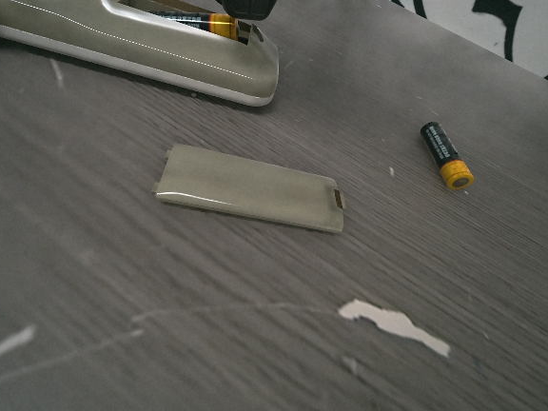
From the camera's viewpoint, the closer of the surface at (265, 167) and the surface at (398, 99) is the surface at (265, 167).
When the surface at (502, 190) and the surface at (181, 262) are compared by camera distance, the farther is the surface at (502, 190).
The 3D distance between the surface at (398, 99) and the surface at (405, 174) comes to 8.3 cm.
